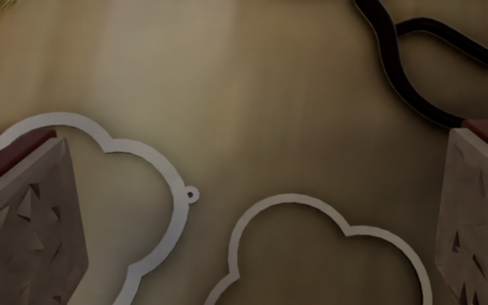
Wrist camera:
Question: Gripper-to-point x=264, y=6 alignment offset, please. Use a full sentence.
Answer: Lining the jaws up with point x=264, y=6 requires a translation of 0.1 centimeters right and 1.8 centimeters up.

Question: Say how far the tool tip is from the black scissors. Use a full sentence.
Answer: The Euclidean distance from the gripper fingertips to the black scissors is 13.2 centimeters.

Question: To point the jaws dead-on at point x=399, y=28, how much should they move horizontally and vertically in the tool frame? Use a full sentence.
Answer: Getting the TCP in line with point x=399, y=28 takes 5.4 centimeters right and 1.1 centimeters up.

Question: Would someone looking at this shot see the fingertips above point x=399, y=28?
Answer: No.

